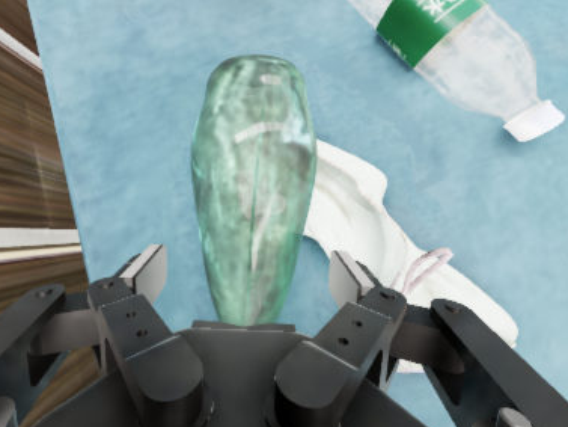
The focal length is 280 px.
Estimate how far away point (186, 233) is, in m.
0.260
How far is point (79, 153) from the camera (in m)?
0.279
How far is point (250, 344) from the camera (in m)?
0.074
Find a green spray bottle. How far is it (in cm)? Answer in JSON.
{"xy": [259, 219], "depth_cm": 17.3}
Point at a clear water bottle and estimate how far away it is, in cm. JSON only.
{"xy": [449, 17], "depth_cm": 22.5}
